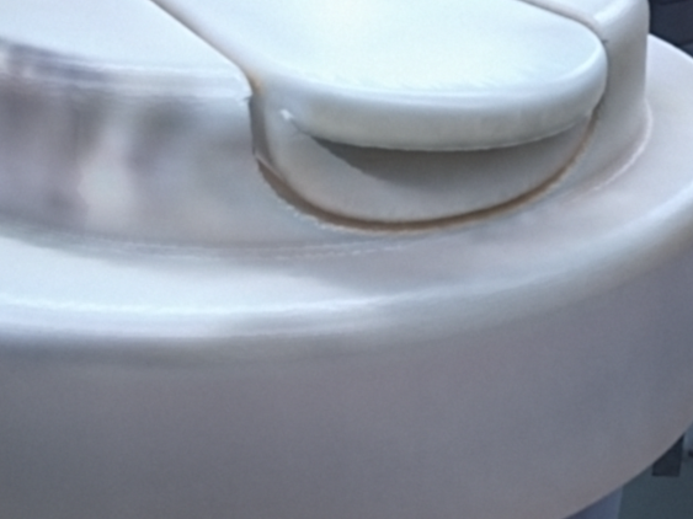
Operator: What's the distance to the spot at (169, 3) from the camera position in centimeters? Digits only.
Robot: 6.7
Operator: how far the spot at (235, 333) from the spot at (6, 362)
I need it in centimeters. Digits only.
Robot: 1.2
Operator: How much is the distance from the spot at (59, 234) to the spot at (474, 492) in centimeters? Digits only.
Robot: 2.8
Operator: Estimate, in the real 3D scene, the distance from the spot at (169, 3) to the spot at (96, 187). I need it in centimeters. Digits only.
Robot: 1.7
